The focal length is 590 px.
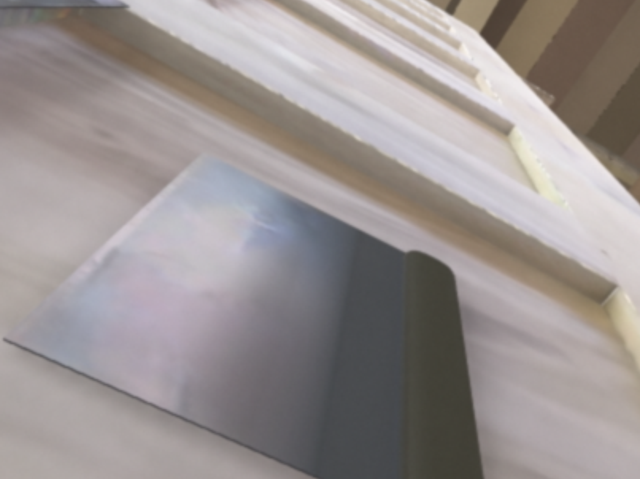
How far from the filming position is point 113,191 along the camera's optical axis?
16.0cm

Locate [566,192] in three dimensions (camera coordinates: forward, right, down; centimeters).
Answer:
(39.2, 16.9, -3.2)

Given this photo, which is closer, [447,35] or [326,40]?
[326,40]

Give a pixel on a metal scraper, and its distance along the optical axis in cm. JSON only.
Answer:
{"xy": [219, 337], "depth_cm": 12.9}

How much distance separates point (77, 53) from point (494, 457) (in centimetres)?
19.7

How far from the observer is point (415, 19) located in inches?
41.82

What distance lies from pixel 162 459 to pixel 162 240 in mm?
61

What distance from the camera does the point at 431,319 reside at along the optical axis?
0.17m

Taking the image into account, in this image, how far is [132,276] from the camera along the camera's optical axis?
132mm

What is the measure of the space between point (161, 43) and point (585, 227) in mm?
250

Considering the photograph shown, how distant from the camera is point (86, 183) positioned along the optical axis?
0.515 feet

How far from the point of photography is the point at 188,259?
0.481 ft

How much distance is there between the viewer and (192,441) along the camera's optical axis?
0.354 feet

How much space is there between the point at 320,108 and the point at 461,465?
0.18 m

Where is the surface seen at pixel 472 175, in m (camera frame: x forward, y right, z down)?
(0.305, 0.081, -0.034)

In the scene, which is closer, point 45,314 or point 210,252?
point 45,314

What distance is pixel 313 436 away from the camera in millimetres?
117

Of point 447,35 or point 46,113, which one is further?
point 447,35
